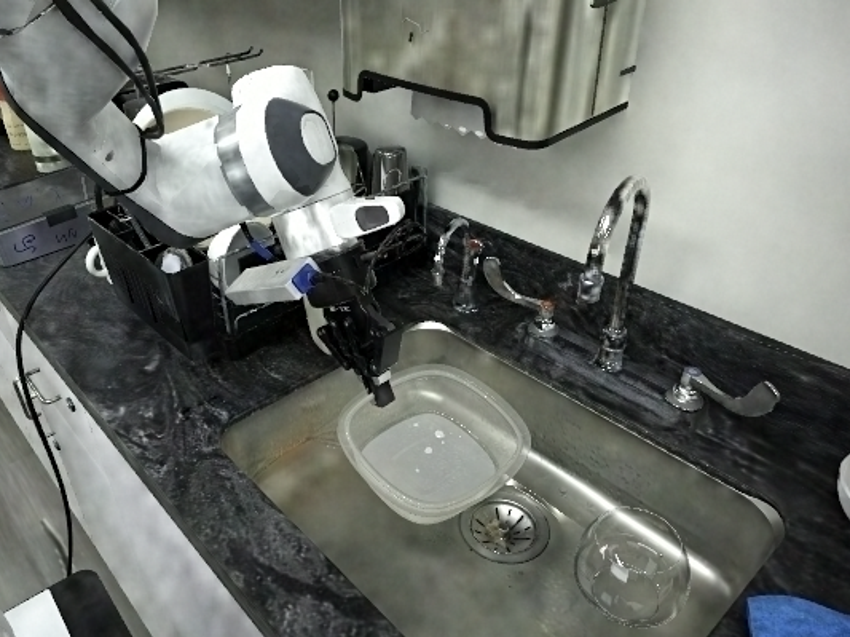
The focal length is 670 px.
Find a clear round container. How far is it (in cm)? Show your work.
Location: (638, 585)
Endpoints: (632, 507), (632, 627)
Size in pixels = 627 − 507 = 120 px
Actual size ≈ 12.9 cm
Depth = focal length × actual size ÷ size in pixels = 670 × 12.9 ÷ 120 = 72.0 cm
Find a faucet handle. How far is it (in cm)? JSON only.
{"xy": [742, 406], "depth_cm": 72.6}
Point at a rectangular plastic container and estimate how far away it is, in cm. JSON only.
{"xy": [463, 439], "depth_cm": 74.4}
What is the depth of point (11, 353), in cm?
140.9
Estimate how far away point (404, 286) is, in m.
1.10
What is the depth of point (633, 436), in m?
0.81
